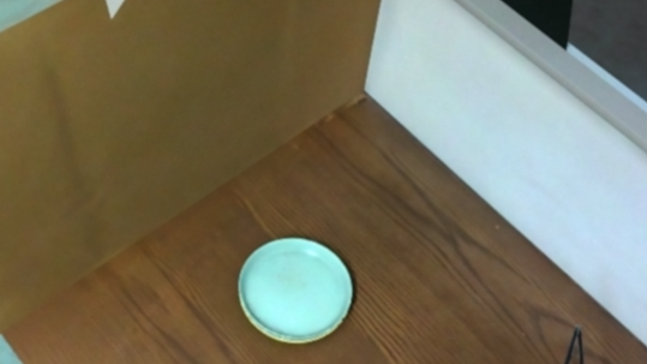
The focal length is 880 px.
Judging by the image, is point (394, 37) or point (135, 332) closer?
point (135, 332)

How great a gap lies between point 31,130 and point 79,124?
0.08 metres

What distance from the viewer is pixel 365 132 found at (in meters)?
1.67

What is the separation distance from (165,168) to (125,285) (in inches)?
8.38

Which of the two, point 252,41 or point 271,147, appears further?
point 271,147

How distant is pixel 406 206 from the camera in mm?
1589

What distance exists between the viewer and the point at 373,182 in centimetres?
161.0

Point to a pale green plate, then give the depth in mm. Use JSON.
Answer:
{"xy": [304, 294], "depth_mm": 1452}

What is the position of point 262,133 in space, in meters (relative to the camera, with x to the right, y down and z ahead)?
(-0.109, -0.085, 1.552)

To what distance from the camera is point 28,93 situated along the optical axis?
3.437 feet

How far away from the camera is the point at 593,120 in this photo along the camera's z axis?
129.8 centimetres

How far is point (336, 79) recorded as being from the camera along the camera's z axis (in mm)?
1614

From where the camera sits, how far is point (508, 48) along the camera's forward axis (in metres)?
1.35

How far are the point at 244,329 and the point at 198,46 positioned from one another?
47.4 centimetres

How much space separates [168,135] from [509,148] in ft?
1.84

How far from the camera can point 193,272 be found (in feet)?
4.84

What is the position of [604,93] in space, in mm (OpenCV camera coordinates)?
(397, -126, 1279)
